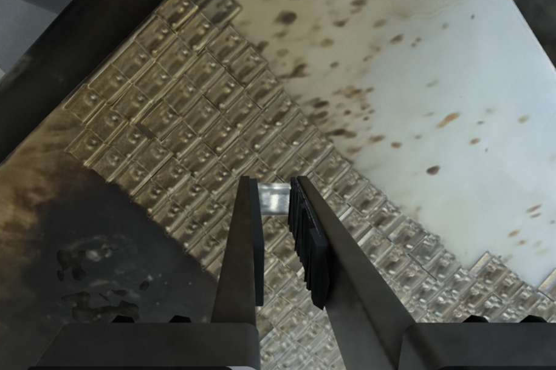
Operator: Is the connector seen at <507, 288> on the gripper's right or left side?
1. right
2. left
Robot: 1
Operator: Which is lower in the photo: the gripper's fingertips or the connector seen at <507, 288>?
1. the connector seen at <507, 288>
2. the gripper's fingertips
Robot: 1
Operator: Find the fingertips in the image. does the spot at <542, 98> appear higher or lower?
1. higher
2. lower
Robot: 1
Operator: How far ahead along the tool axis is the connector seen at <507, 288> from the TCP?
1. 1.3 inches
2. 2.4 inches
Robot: 1
